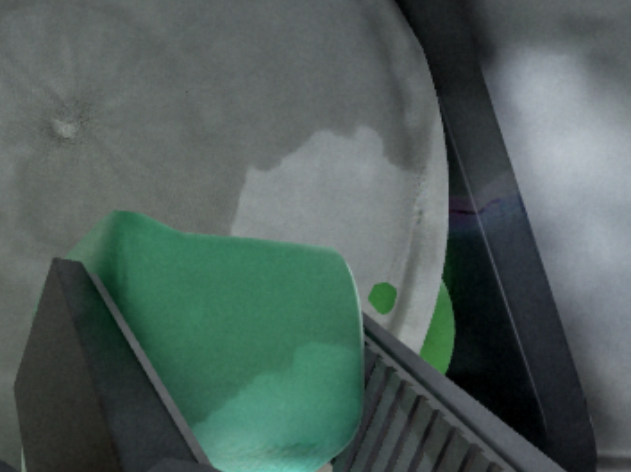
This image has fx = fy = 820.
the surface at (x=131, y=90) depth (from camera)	221 millimeters
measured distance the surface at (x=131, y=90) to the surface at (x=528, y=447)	145 millimeters
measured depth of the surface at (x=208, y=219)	222 millimeters
